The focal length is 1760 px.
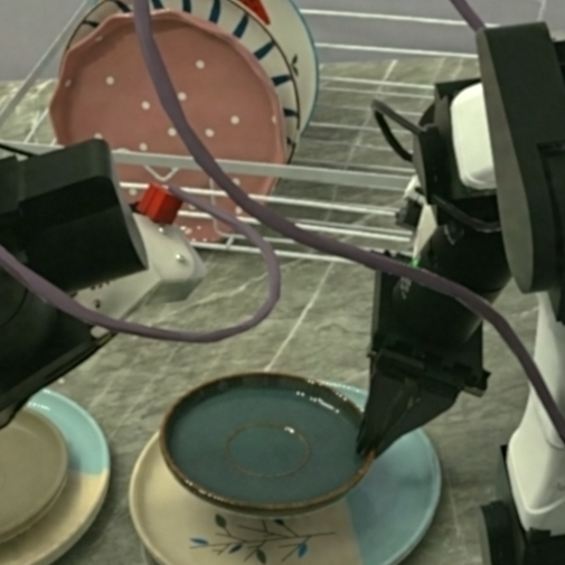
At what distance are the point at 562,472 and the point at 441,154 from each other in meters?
0.21

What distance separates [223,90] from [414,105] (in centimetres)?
27.7

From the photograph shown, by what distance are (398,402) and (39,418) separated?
26.1cm

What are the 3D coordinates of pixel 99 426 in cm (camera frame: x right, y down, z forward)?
(-12.8, 10.1, 124.0)

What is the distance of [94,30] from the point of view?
4.450 ft

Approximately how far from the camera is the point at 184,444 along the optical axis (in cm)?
116.5

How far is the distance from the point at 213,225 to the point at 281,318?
0.11 m

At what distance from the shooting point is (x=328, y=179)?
130.3cm

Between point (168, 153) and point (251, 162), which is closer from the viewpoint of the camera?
point (251, 162)

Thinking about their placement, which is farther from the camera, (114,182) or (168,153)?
(168,153)

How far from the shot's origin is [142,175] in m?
1.41

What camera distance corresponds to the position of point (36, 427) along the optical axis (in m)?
1.24

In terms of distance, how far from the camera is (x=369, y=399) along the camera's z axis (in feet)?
3.68

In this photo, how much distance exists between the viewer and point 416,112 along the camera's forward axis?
5.166 ft

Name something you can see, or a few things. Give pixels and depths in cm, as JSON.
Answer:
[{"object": "dark teal small plate", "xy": [307, 434], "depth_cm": 118.2}, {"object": "white wire dish rack", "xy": [274, 170], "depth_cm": 131.2}]

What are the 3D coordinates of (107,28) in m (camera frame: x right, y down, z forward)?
(-0.135, -0.196, 1.357)

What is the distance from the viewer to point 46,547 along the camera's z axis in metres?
1.16
